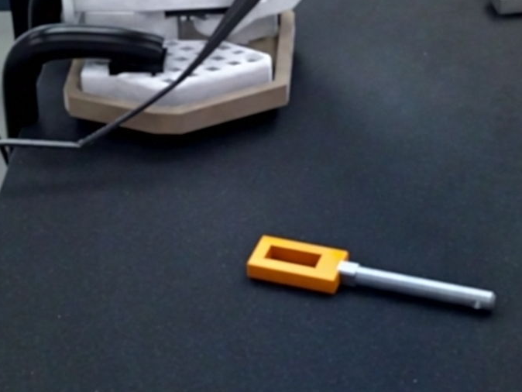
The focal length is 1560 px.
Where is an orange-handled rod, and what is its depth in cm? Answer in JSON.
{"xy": [337, 273], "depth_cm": 61.3}
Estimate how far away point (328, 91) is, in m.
0.749
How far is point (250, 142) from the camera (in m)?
0.714
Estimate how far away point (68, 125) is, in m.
0.737
